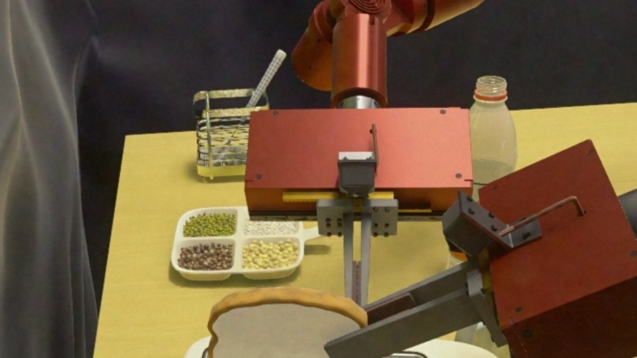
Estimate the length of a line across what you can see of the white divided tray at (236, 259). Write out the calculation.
Real size ≈ 15.4 cm
Edges: (173, 244), (308, 241)
Size in the image = √((308 - 173)² + (244 - 241)²) = 135 px
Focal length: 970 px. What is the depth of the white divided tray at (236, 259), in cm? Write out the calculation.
Depth = focal length · real size / size in the image = 970 · 15.4 / 135 = 110.7 cm
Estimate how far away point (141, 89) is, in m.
1.86
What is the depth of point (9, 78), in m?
1.02
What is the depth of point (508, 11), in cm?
188.7
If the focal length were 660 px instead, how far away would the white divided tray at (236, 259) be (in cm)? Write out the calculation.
Depth = focal length · real size / size in the image = 660 · 15.4 / 135 = 75.3 cm
